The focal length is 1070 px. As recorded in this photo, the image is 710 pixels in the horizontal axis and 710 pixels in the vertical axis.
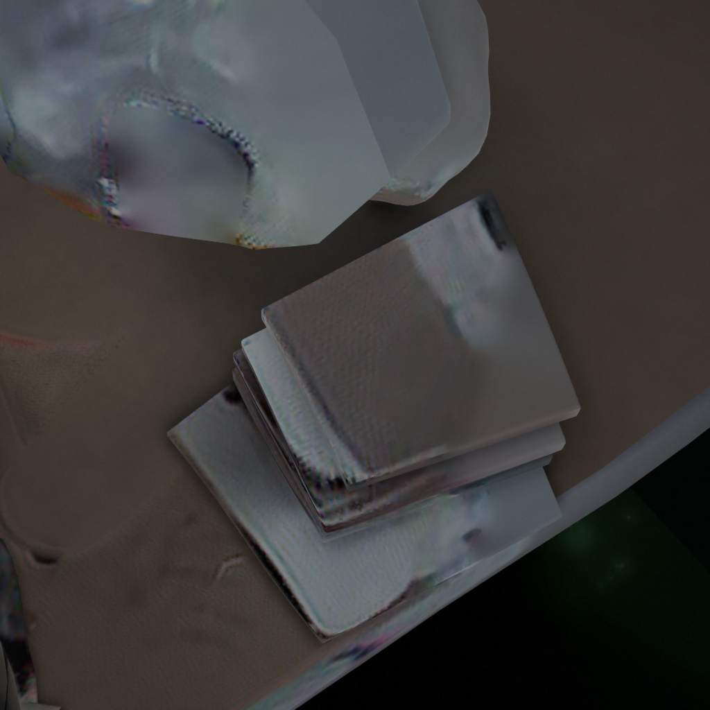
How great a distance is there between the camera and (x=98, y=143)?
1.864 feet

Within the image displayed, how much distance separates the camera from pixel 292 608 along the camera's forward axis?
0.60 metres

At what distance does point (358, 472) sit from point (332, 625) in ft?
0.29

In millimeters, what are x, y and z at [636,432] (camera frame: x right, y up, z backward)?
(177, -48, -668)

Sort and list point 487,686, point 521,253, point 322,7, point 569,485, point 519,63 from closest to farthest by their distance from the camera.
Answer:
point 322,7 < point 569,485 < point 521,253 < point 519,63 < point 487,686

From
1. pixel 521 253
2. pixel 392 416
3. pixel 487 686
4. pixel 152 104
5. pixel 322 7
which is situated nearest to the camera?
pixel 322 7

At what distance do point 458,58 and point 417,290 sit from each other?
138 millimetres

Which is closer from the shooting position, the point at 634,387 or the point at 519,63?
the point at 634,387

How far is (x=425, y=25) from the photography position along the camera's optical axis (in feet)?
1.98

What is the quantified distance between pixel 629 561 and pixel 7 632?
97.2 centimetres

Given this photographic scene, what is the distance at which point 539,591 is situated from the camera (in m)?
1.36

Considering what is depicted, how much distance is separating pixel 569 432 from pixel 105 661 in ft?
1.01

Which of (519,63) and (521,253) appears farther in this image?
(519,63)

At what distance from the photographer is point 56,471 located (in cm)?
63.4

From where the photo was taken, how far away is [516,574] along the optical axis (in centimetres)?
136.5

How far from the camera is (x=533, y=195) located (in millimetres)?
753

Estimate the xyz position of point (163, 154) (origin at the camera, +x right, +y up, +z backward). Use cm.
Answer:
(-10.1, 10.6, -56.3)

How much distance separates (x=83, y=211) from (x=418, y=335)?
0.673 ft

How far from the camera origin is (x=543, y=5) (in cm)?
84.5

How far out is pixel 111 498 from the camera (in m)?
0.63

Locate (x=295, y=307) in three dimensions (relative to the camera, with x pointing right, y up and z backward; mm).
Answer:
(-36, 28, -632)

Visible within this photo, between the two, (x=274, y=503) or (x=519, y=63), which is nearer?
(x=274, y=503)

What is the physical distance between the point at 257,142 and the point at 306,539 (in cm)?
22.7
